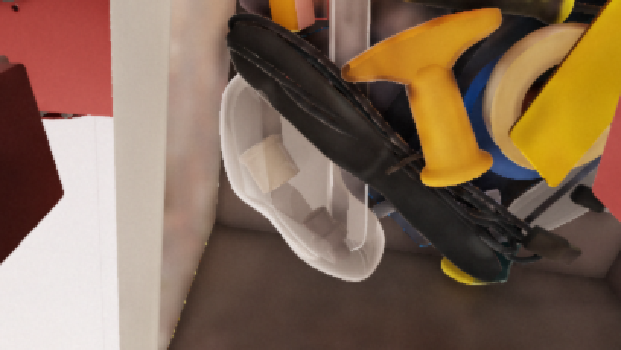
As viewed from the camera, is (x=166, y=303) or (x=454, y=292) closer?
(x=166, y=303)

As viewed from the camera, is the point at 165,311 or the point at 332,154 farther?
the point at 332,154

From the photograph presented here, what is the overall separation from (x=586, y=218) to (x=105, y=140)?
1171 millimetres

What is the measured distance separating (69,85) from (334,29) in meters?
0.72

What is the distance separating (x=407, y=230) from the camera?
313mm

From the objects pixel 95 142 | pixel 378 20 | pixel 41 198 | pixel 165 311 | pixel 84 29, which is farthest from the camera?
pixel 95 142

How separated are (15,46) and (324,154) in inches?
29.10

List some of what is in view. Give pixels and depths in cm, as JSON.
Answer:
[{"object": "beige tape roll", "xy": [515, 75], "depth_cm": 20.6}, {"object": "yellow flat scraper", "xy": [559, 125], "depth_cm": 21.5}, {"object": "translucent plastic packaging", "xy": [279, 172], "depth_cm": 24.5}]

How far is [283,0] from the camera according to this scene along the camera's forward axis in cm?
22.1

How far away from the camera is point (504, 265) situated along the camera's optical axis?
0.29 meters

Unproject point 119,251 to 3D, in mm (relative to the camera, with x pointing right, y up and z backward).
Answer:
(-72, -29, -186)

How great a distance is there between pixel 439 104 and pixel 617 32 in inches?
3.26

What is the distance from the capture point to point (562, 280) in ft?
1.06

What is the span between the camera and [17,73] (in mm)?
70

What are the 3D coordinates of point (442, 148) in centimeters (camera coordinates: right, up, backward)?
(6.3, 1.3, -21.6)

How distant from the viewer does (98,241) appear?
1.40 meters

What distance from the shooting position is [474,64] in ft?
0.84

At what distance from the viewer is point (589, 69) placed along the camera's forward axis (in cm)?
20.1
